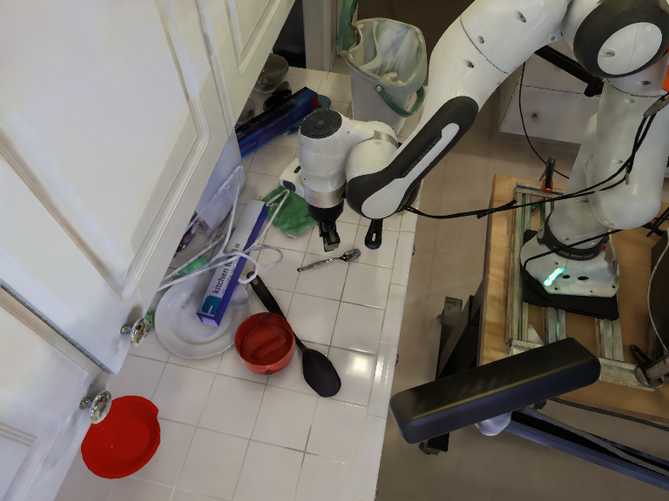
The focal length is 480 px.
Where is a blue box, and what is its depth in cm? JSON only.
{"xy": [268, 123], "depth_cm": 134.0}
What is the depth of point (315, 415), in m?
0.968
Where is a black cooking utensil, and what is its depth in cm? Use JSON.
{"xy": [314, 367], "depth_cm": 98.9}
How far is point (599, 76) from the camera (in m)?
0.610
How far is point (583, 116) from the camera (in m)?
2.366
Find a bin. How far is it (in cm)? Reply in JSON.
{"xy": [388, 56], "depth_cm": 139.8}
